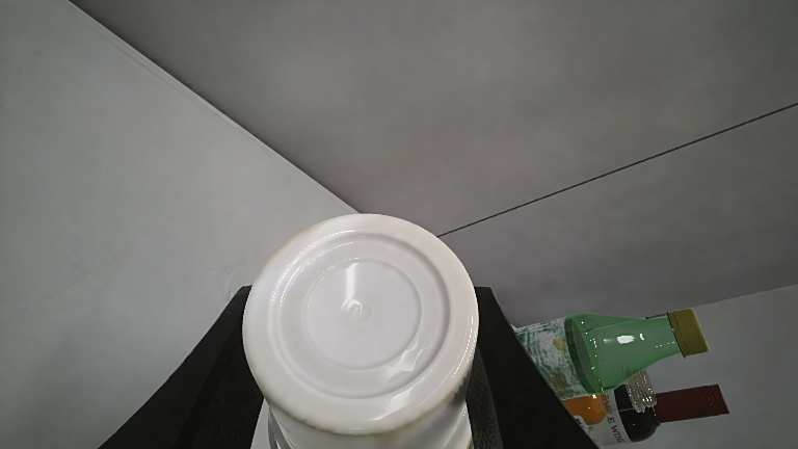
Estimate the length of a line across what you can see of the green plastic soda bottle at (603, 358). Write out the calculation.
Actual size ≈ 5.8 cm
Edges: (592, 313), (612, 390)
Apparent size = sqrt((612 - 592)^2 + (390 - 313)^2) = 80 px
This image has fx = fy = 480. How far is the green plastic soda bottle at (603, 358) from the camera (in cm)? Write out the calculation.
Depth = focal length * actual size / apparent size = 480 * 5.8 / 80 = 34.8 cm
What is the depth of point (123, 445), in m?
0.078
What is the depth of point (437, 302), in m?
0.098
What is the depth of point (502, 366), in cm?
9.3
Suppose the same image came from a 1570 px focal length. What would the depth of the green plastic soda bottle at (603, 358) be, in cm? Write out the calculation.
Depth = focal length * actual size / apparent size = 1570 * 5.8 / 80 = 113.8 cm
